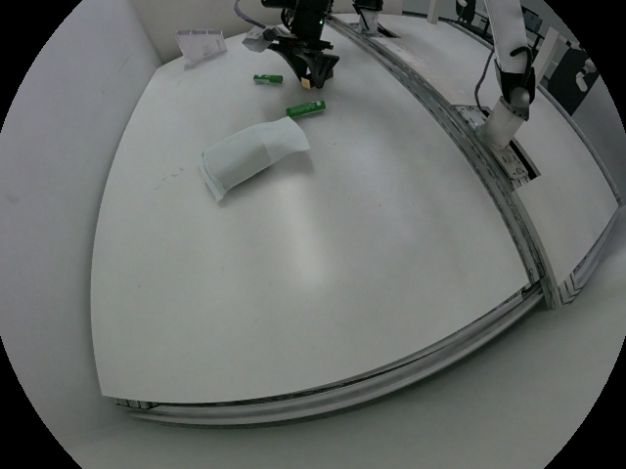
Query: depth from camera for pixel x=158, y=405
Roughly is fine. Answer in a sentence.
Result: The camera depth at pixel x=158, y=405 is 22 centimeters.
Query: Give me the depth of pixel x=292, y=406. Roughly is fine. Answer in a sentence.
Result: The distance from the camera to pixel x=292, y=406 is 24 centimeters.
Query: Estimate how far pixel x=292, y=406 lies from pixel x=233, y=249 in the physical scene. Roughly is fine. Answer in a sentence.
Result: As the crow flies, pixel x=233, y=249 to pixel x=292, y=406 is 23 centimeters.
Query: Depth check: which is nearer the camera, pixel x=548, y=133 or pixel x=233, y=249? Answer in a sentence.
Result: From the camera's viewpoint, the closer of pixel x=548, y=133 and pixel x=233, y=249 is pixel x=233, y=249.
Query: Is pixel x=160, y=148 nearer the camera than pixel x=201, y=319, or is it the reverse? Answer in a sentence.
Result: Of pixel x=160, y=148 and pixel x=201, y=319, the shallower in depth is pixel x=201, y=319.
